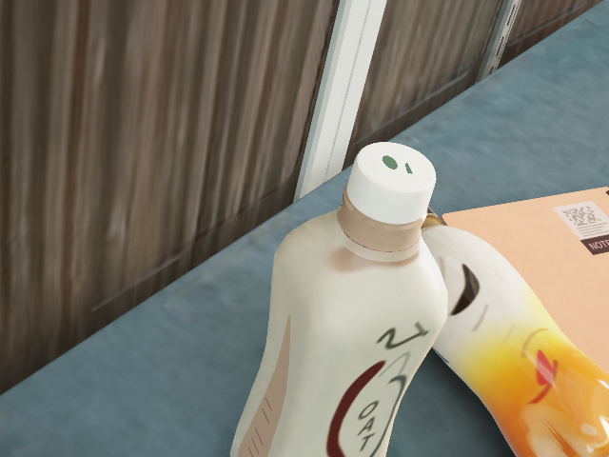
Operator: Which of these is closer to the viewer: the cream bottle at (331, 332) or the spot at pixel (478, 64)?
Robot: The cream bottle at (331, 332) is in front.
Operator: Which of these is closer to the viewer: the spot at pixel (338, 424) or the spot at pixel (193, 158)?
Robot: The spot at pixel (338, 424) is in front.
Operator: What's the distance to the spot at pixel (235, 92) from the camera position? Give it in centimeters.
Robot: Estimated at 65.7 cm.
Operator: I'm wondering how far the cream bottle at (331, 332) is from the spot at pixel (478, 64). Give it in centimeters.
Robot: ~64.3 cm
Operator: How much distance lies between the spot at pixel (193, 158) and the spot at pixel (492, 422), point to point? Give it in centimeters.
Robot: Roughly 24.6 cm in a straight line.
Operator: How far does the camera sit from the spot at pixel (492, 422)? Give it in centimeters.
Robot: I'd estimate 58.2 cm.
